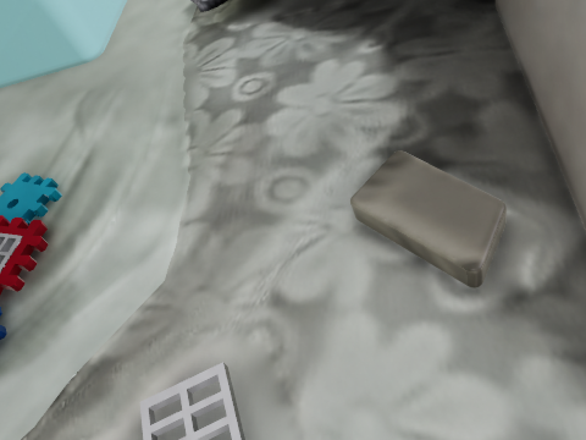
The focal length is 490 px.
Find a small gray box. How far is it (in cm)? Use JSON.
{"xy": [449, 219], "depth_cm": 20.2}
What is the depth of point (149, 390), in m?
0.203
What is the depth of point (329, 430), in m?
0.175
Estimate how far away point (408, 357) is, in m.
0.184
